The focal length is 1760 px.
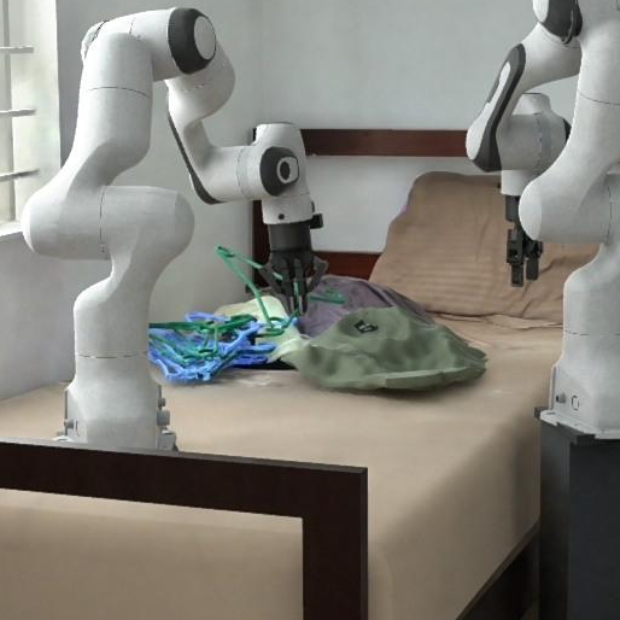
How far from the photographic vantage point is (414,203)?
408.2 centimetres

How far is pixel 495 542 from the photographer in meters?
2.682

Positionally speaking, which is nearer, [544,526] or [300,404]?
[544,526]

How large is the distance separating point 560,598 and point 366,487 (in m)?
0.833

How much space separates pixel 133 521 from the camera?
227.2 centimetres

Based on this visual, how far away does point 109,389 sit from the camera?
2575mm

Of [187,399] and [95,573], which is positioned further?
[187,399]

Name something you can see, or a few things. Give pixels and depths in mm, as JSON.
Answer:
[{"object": "green plastic hanger", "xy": [233, 267], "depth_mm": 3306}, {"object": "grey-green shirt", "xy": [355, 349], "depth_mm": 3260}]

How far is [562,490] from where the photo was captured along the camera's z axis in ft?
9.122

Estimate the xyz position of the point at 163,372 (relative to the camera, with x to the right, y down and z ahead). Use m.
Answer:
(-0.278, 0.118, 3.339)

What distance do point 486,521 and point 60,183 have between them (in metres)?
0.805

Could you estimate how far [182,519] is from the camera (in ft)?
7.457

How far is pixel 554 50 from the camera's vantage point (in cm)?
281.4

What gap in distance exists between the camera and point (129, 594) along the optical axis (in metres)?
2.252

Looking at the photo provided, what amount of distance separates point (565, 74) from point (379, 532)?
0.982m

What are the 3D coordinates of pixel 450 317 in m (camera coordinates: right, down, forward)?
(0.307, 0.017, 3.844)

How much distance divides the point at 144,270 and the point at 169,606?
0.557 m

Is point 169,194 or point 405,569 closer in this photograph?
point 405,569
